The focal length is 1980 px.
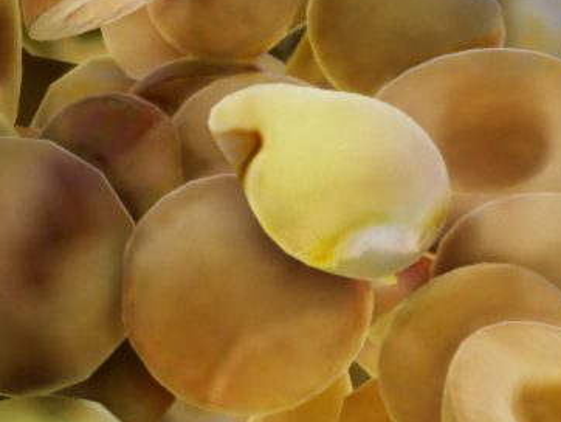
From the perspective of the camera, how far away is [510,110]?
0.491 meters

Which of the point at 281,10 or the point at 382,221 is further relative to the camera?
the point at 281,10

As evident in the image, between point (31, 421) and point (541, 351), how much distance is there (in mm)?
115

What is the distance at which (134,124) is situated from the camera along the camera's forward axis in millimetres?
491

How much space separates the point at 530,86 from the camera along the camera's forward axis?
492 millimetres

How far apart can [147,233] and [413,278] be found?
0.411 feet

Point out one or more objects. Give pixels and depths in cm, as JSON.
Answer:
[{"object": "notched peach", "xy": [347, 199], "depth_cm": 42.8}]

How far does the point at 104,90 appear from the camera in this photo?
1.859 feet

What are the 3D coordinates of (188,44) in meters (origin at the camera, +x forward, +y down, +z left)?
(0.526, -0.044, 0.024)

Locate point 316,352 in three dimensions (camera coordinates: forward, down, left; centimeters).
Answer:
(45.0, 3.2, -0.8)

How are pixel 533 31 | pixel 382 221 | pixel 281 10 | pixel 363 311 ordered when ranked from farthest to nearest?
pixel 533 31 > pixel 281 10 > pixel 363 311 > pixel 382 221

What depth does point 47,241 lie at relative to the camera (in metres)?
0.447

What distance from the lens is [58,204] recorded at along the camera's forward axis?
0.451 m

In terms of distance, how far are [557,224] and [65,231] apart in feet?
0.363

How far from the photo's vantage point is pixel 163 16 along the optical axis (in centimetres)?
52.4

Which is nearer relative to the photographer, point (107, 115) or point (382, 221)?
point (382, 221)

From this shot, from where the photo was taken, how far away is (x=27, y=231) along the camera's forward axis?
1.462 ft

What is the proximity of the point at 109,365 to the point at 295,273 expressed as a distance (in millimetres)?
75
